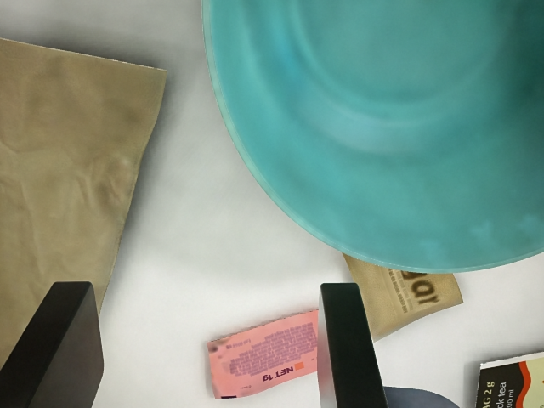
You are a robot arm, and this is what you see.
Query: How far sideways must you move the gripper to be aligned with the pink packet at (x=289, y=358)?
Result: right by 2.0 cm
Query: In this camera frame, is the pink packet at (x=289, y=358) above or below where the gripper is pointing, i.e. should it move up or down?
Result: down
Query: Quick sanity check: is the point at (x=92, y=109) closer than 28 cm to the end effector tips? (yes/no)
Result: yes
Query: Distance from the end of the fingers to the point at (x=418, y=40), please.
Result: 16.2 cm
